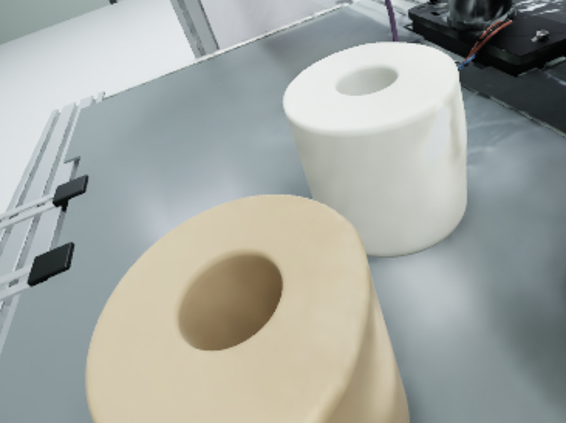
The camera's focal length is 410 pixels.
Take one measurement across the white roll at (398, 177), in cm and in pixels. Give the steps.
True size: about 14.0 cm
Endpoints: (356, 46), (423, 251)
Apparent size = sqrt((423 - 356)^2 + (251 - 46)^2) = 216 px
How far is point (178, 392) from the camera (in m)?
0.121
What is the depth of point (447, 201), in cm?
24.4
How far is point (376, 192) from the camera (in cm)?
22.9
